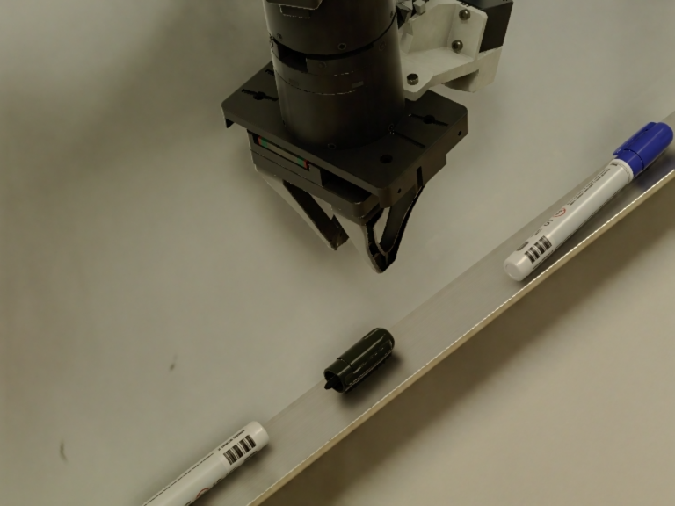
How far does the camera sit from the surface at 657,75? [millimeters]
1016 mm
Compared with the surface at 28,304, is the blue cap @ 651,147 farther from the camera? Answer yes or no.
yes
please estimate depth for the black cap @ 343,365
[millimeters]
905 mm
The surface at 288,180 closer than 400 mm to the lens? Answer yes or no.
no
